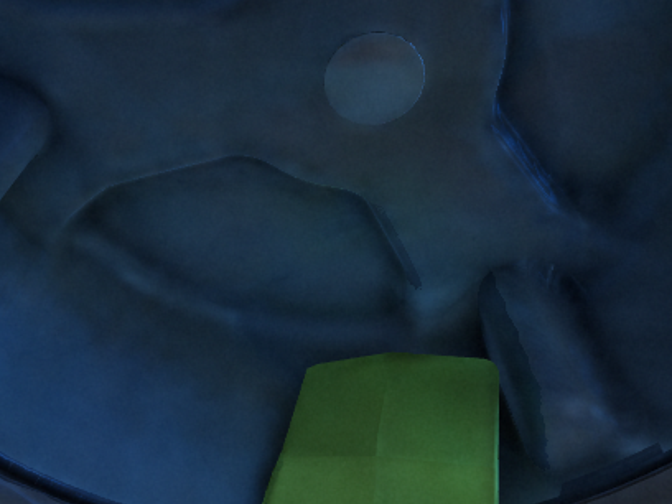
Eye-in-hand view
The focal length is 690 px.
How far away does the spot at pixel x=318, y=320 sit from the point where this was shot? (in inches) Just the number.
10.1

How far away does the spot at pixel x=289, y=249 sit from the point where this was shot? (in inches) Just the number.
9.5

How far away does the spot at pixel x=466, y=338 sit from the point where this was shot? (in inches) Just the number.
9.7

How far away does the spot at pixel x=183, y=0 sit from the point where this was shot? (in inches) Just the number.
6.9

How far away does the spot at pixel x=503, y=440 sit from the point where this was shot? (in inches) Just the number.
8.5

